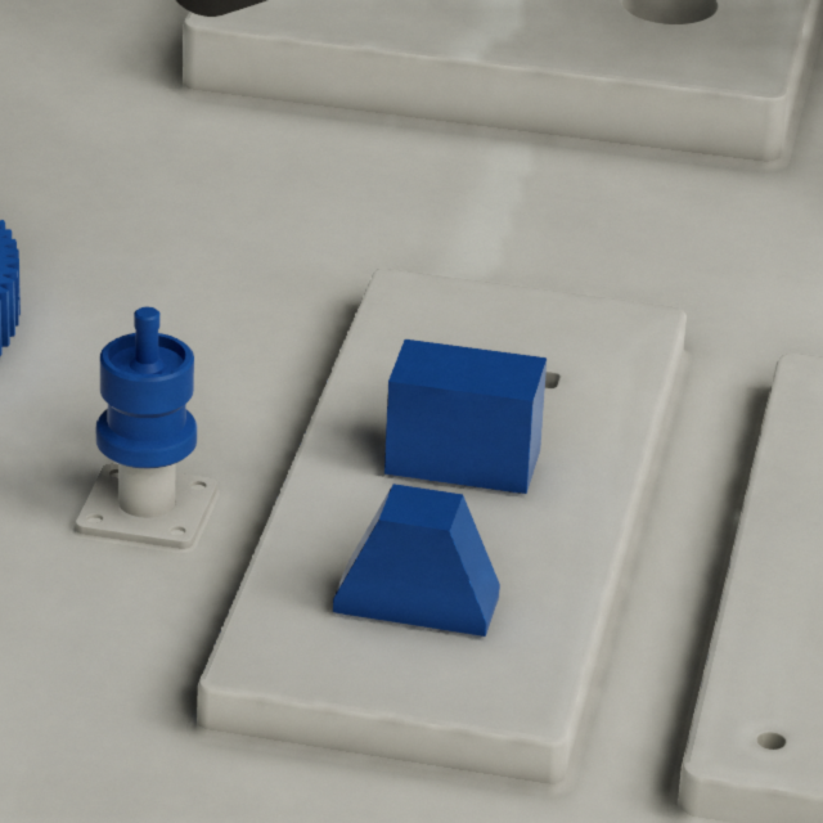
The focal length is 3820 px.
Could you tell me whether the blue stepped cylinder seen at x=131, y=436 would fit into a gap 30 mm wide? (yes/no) yes
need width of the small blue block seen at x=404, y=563 19 mm
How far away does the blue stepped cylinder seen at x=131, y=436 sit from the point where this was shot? 546 mm
